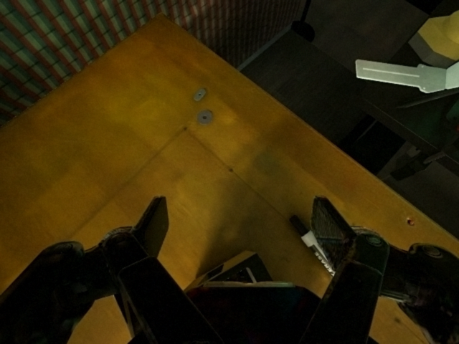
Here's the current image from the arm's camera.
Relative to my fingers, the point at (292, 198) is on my right.
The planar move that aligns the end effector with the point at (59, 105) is 28.7 centimetres to the left and 3.5 centimetres up.
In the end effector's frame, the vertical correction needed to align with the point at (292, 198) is 8.7 centimetres down.
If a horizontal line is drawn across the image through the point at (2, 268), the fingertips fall above it.
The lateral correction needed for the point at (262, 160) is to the right.
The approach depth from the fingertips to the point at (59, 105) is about 26.5 centimetres.
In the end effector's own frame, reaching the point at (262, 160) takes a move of 4.4 centimetres to the right, 4.1 centimetres down and 20.4 centimetres forward.
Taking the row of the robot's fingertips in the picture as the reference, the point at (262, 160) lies above it.
